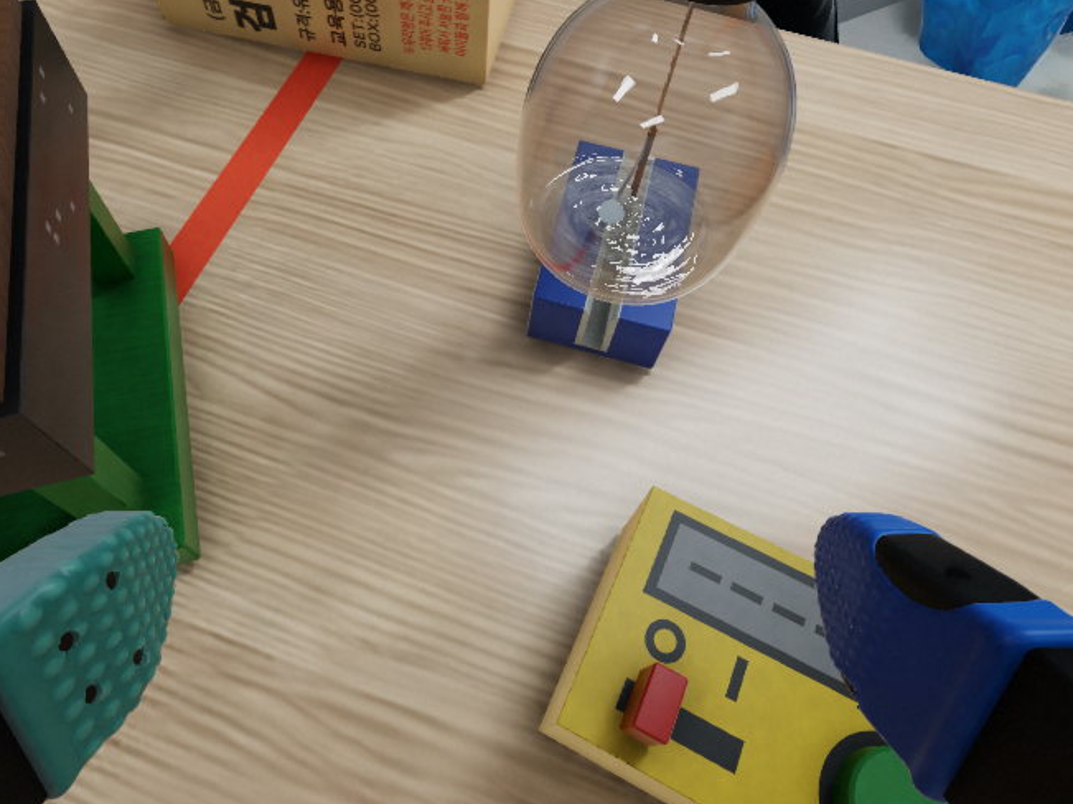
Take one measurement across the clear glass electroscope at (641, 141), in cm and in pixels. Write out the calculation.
Physical span ≈ 8.2 cm
Edges: (520, 112), (781, 175)
Span in the image = √((781 − 520)² + (175 − 112)²) = 268 px
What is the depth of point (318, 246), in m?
0.312
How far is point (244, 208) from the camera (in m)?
0.320
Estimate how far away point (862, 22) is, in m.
1.647
